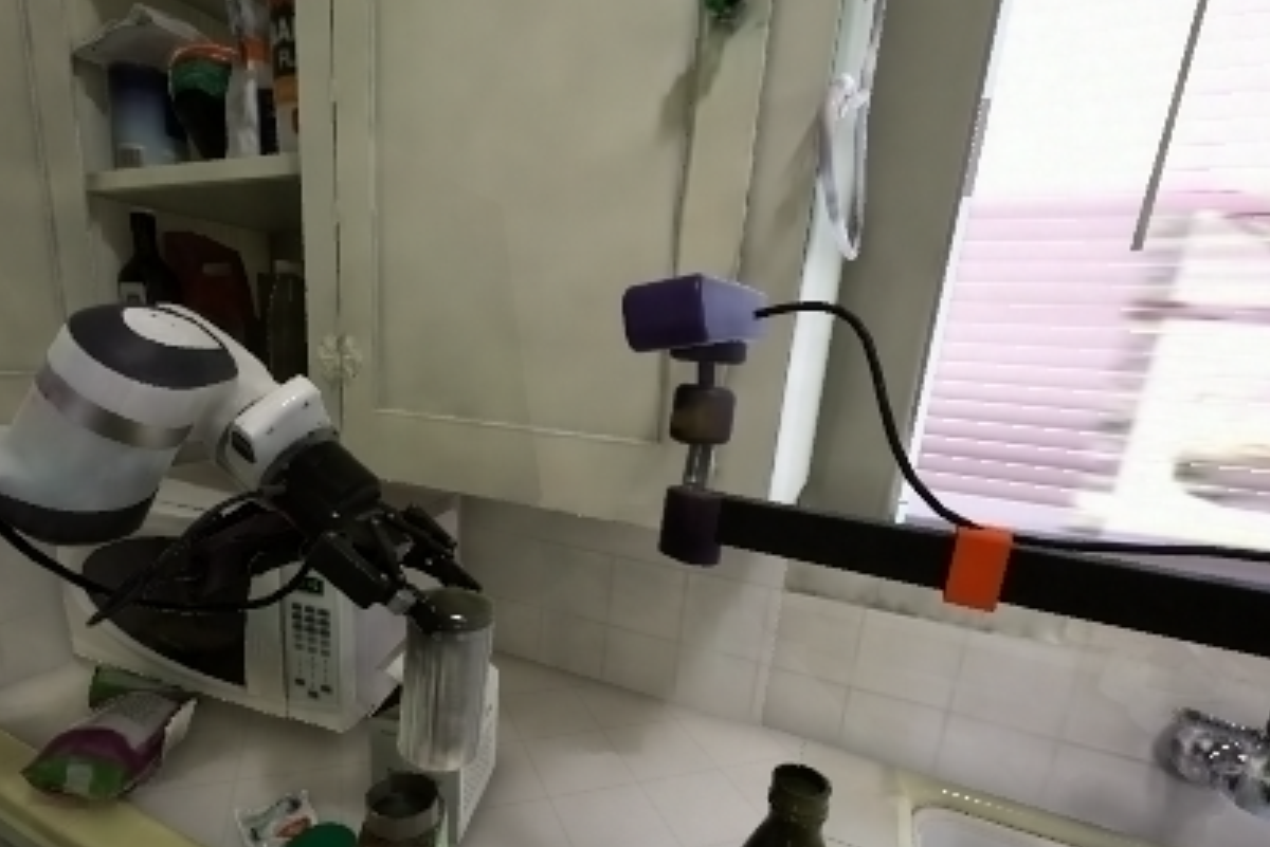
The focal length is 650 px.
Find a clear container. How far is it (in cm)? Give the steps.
Location: (439, 734)
Edge pixels: (403, 694), (485, 701)
Span in the image = sqrt((485 - 403)**2 + (701 - 694)**2) = 82 px
Physical span ~ 6.4 cm
Depth = focal length * physical span / span in the image = 650 * 6.4 / 82 = 50.7 cm
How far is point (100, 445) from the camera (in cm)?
42.9
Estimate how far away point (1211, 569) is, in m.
0.65
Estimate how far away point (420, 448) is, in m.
0.65
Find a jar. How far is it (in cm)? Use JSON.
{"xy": [414, 820], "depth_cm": 51.1}
